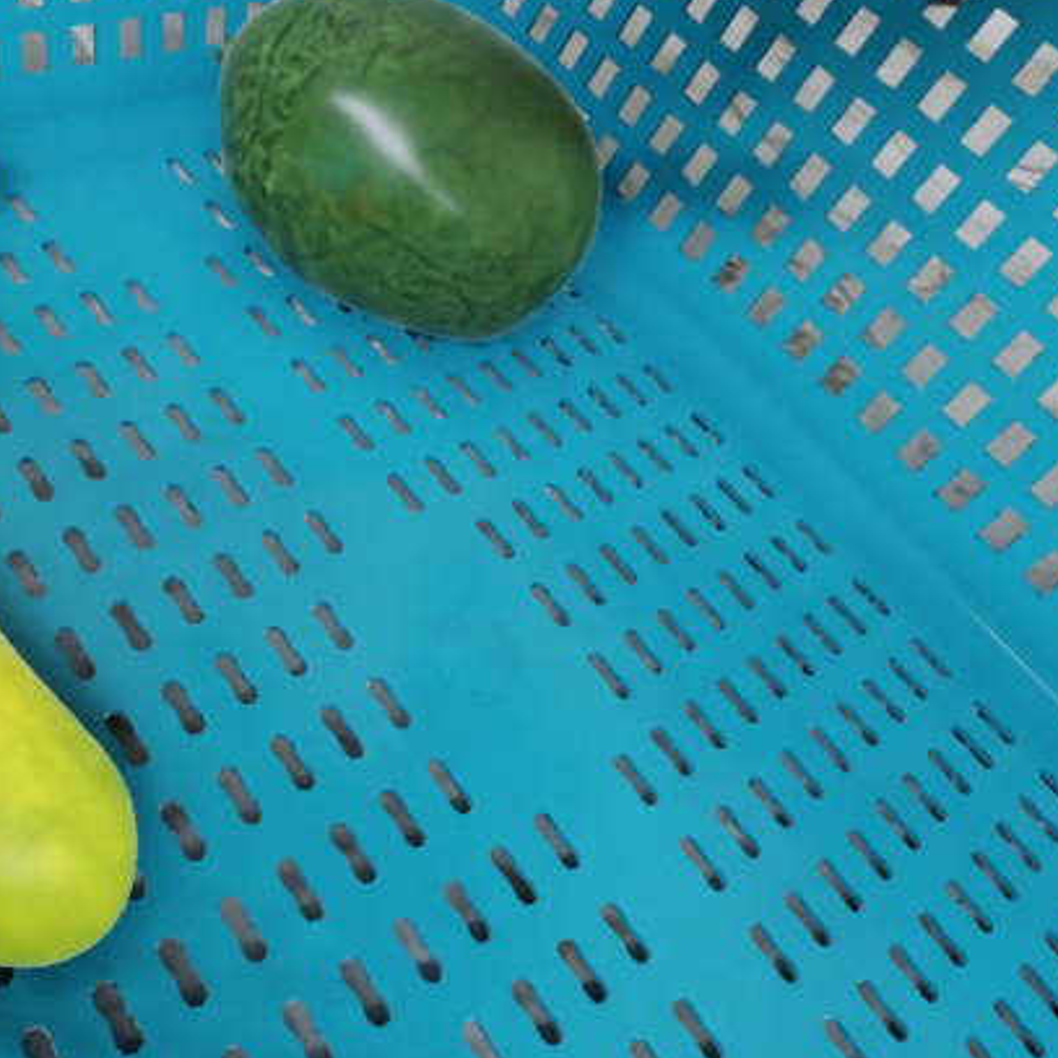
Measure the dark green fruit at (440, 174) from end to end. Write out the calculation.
True span ≈ 7.6 cm
Edges: (218, 64), (589, 249)
Apparent span = √((589 - 218)² + (249 - 64)²) = 415 px
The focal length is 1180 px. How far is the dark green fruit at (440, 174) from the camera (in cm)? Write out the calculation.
Distance from the camera = focal length × true span / apparent span = 1180 × 7.6 / 415 = 21.6 cm
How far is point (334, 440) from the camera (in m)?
0.213
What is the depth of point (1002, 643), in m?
0.228
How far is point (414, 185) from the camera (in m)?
0.203
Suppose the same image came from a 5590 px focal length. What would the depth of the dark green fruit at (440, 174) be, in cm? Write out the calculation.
Distance from the camera = focal length × true span / apparent span = 5590 × 7.6 / 415 = 102.4 cm
